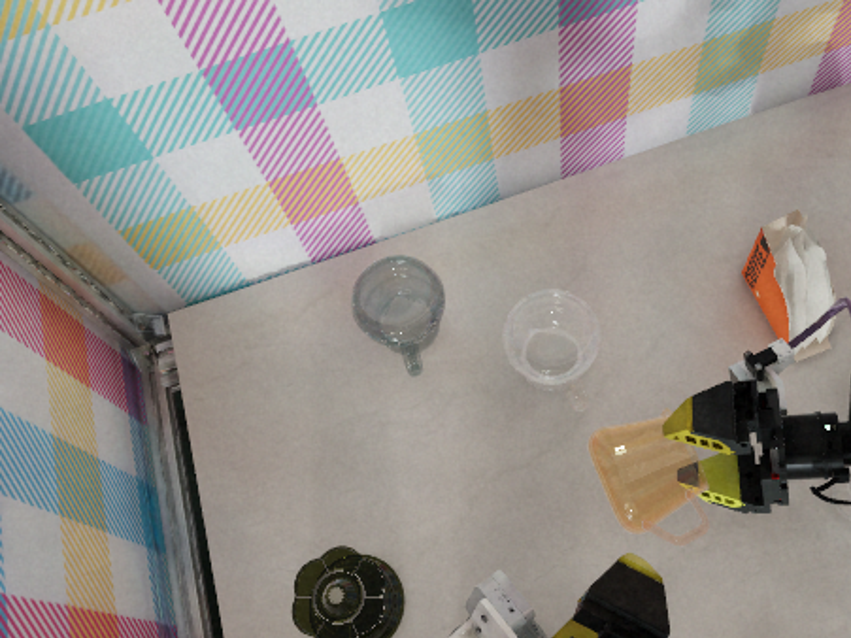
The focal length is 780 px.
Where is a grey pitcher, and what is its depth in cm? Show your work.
Position in the image: (402, 301)
Edge pixels: (375, 341), (436, 273)
Size in pixels = √((436 - 375)² + (341 - 273)²) = 91 px
True size ≈ 10.4 cm
Depth = focal length · true size / size in pixels = 780 · 10.4 / 91 = 89.1 cm
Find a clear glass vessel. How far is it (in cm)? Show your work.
Position in the image: (536, 346)
Edge pixels: (502, 337), (596, 355)
Size in pixels = √((596 - 502)² + (355 - 337)²) = 96 px
True size ≈ 10.4 cm
Depth = focal length · true size / size in pixels = 780 · 10.4 / 96 = 84.5 cm
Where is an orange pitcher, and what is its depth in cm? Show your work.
Position in the image: (623, 452)
Edge pixels: (629, 423), (680, 545)
Size in pixels = √((680 - 629)² + (545 - 423)²) = 132 px
True size ≈ 11.5 cm
Depth = focal length · true size / size in pixels = 780 · 11.5 / 132 = 68.0 cm
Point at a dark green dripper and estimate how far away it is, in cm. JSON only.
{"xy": [378, 606], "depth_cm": 77.6}
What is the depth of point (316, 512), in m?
0.895
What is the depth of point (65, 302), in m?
0.910
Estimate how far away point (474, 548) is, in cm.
86.2
